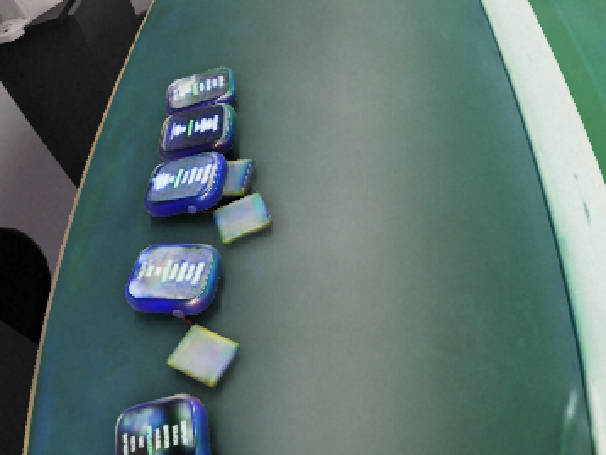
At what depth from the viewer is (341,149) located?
31.7cm

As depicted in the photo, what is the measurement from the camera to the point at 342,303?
10.19 inches

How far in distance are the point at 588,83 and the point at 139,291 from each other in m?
0.339

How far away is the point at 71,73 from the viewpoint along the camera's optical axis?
0.554 meters

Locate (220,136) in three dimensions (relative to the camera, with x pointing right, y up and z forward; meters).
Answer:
(-0.051, 0.057, 0.312)

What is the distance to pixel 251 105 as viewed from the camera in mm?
350

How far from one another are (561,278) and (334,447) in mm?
151

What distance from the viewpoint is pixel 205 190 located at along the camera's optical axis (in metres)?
0.287

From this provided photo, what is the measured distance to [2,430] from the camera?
1.103 ft

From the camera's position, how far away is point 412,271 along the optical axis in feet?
0.867

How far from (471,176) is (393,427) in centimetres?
15.6

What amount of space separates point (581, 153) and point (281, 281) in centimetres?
20.6

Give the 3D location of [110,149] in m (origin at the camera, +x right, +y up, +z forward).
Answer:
(-0.137, 0.059, 0.348)

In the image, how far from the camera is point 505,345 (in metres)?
0.235

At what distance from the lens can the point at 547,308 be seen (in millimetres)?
242

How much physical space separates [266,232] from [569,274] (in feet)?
0.557

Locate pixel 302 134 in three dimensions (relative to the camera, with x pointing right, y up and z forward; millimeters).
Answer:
(-1, 61, 328)

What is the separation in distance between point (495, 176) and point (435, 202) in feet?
0.141
